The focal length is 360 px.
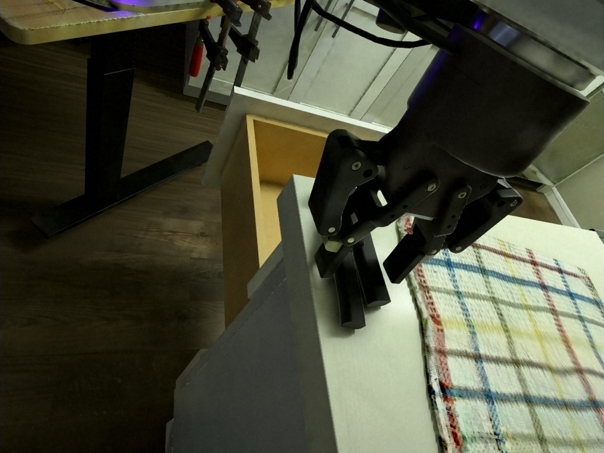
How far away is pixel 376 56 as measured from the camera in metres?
1.535

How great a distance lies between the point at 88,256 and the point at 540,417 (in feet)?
3.799

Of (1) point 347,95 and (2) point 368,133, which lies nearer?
(2) point 368,133

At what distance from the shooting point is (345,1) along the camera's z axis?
1317 millimetres

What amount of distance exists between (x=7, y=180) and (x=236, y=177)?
2.791ft

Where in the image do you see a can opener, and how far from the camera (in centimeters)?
[377,286], 27.5 centimeters

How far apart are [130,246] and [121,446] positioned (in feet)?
1.831

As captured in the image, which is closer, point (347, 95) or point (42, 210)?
point (42, 210)

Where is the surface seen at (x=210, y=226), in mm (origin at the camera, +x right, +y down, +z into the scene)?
(-335, -1, 1332)

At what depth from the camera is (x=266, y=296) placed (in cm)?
40.9

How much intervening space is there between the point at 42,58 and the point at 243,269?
54.88 inches

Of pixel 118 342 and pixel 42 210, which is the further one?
pixel 42 210

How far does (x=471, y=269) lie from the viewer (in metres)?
0.350

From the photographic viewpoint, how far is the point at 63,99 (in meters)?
1.351

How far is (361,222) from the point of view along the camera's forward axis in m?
0.223

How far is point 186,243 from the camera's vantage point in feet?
4.117

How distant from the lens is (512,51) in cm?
15.5

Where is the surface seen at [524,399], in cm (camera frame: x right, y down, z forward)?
(17.9, 13.9, 29.3)
